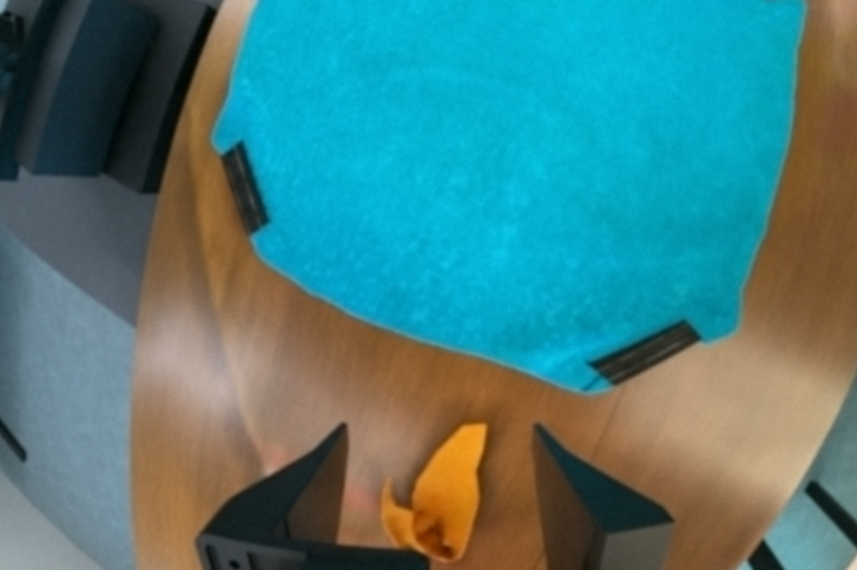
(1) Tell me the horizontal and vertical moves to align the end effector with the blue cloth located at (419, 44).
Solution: 0.011 meters left and 0.181 meters up in the gripper's frame.
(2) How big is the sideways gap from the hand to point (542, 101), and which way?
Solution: 0.051 meters right.
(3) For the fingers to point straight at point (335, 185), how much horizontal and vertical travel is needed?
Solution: Adjust 0.055 meters left and 0.108 meters up.
